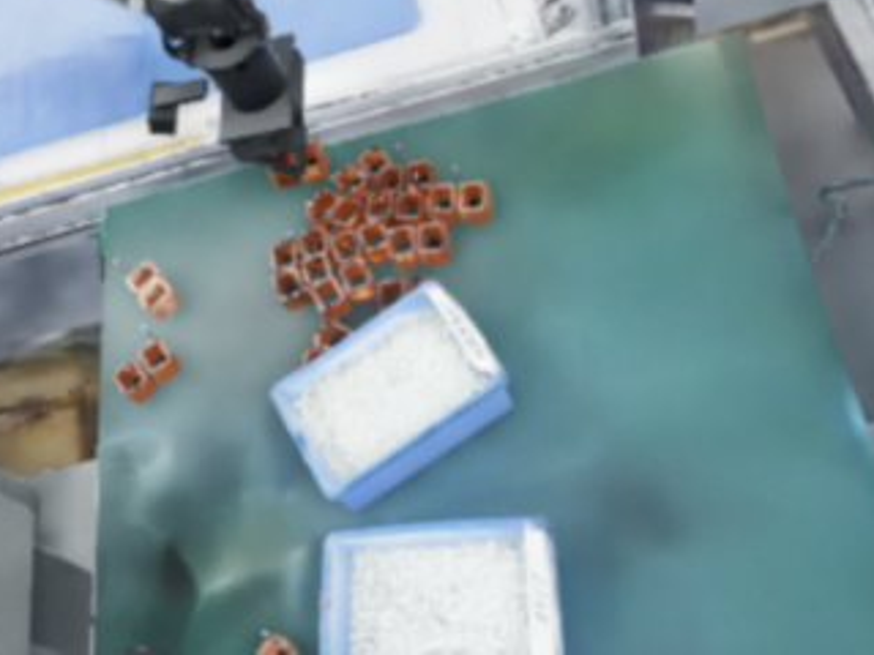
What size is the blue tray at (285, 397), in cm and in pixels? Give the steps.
True size ≈ 16.3 cm
Edge pixels: (303, 454), (481, 335)
Apparent size = √((481 − 303)² + (454 − 335)²) = 214 px
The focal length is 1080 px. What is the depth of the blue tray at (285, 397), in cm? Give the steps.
Depth = focal length × true size / apparent size = 1080 × 16.3 / 214 = 82.3 cm
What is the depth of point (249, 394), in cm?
92.8
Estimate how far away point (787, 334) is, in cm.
80.7
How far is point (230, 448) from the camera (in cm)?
90.7
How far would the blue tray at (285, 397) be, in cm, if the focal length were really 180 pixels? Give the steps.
Depth = focal length × true size / apparent size = 180 × 16.3 / 214 = 13.7 cm
